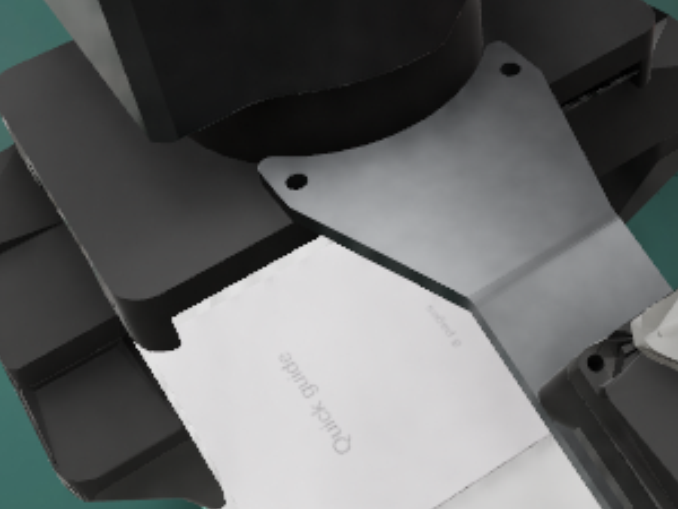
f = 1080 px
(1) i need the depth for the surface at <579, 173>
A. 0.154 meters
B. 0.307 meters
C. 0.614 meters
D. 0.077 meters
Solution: A.
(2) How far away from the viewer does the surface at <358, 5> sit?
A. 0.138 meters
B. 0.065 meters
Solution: A.
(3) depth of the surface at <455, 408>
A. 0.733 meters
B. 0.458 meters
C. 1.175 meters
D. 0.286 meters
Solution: D.
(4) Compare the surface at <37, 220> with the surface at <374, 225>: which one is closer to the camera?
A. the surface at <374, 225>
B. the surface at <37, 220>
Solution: A.
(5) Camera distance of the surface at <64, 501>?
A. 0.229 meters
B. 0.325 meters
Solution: B.
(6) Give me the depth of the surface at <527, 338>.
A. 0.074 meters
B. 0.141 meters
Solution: B.
